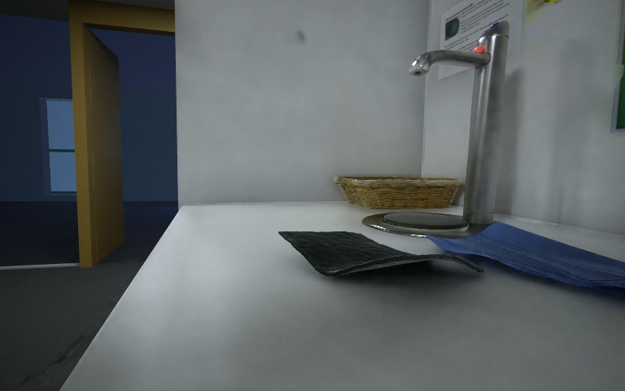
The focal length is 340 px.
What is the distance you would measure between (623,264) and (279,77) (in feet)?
2.126

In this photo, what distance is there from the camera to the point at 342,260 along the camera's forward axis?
30.2cm

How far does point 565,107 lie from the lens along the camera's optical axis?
52.0 cm

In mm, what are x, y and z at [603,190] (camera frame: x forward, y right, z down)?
(472, 400, -7)

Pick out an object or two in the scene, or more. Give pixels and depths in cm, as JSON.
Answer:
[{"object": "round metal disc", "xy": [440, 223], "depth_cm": 47.3}, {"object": "brown wicker basket", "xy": [433, 189], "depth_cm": 70.2}, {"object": "blue cloth", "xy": [598, 268], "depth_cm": 29.2}]

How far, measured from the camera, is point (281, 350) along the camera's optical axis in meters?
0.166

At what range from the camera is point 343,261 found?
0.987ft

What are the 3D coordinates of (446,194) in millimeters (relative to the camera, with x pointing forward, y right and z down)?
(715, 279, -3)

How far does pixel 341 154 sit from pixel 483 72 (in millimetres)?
357

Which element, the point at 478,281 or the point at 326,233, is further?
the point at 326,233

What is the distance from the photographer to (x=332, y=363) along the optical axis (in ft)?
0.511

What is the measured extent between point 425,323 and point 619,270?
213 millimetres

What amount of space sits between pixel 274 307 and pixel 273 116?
1.946ft

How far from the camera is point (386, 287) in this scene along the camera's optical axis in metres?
0.254

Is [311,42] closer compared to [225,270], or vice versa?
[225,270]

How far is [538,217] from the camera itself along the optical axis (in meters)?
0.566

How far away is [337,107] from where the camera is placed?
0.793 meters

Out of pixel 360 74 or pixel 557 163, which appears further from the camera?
pixel 360 74
